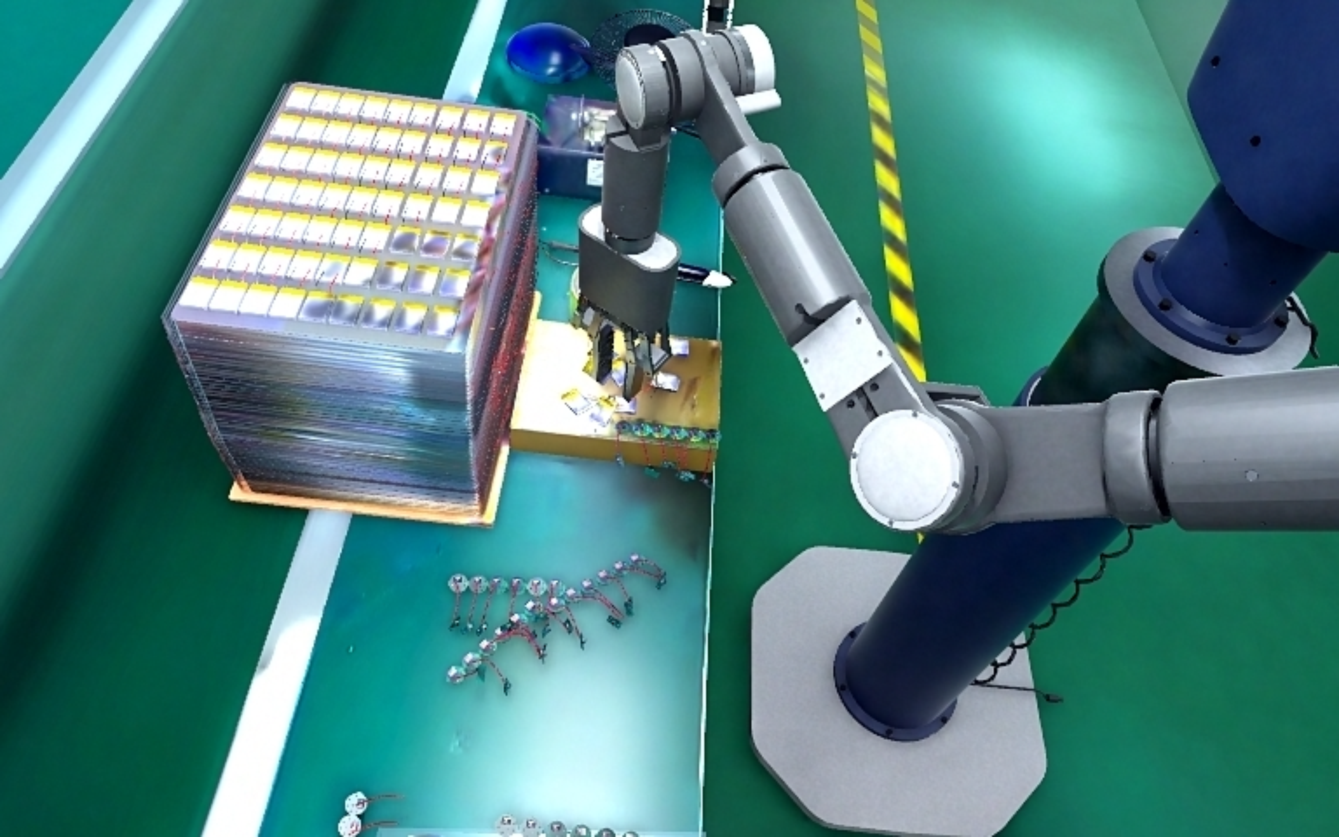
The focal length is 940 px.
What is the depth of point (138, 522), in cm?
88.3
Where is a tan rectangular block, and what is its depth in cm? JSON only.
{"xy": [701, 368], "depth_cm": 100.5}
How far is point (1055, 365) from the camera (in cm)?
97.0
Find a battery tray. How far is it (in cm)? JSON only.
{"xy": [330, 332], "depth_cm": 70.9}
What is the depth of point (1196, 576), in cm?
185.9
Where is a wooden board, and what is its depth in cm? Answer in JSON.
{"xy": [497, 482], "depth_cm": 93.5}
